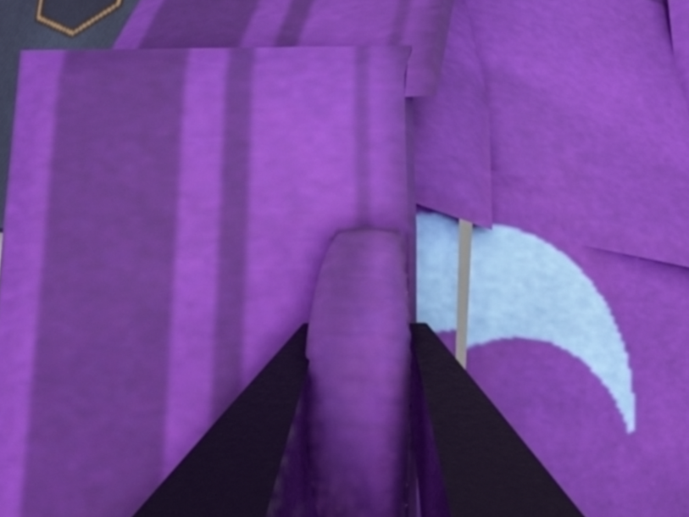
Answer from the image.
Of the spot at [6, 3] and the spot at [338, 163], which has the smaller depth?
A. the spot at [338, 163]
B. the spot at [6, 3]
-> A. the spot at [338, 163]
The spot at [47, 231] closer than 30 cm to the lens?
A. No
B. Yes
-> B. Yes
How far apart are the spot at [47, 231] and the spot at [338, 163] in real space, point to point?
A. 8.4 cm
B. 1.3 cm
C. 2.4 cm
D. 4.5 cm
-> D. 4.5 cm
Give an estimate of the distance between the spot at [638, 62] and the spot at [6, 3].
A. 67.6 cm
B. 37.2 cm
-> B. 37.2 cm
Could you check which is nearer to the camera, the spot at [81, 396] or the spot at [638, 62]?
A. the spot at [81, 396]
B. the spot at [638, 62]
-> A. the spot at [81, 396]
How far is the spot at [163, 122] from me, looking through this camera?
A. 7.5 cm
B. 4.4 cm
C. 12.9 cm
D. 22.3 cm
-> C. 12.9 cm
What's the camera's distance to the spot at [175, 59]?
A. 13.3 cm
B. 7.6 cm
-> A. 13.3 cm
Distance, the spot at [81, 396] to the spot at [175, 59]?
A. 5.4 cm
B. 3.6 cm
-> A. 5.4 cm
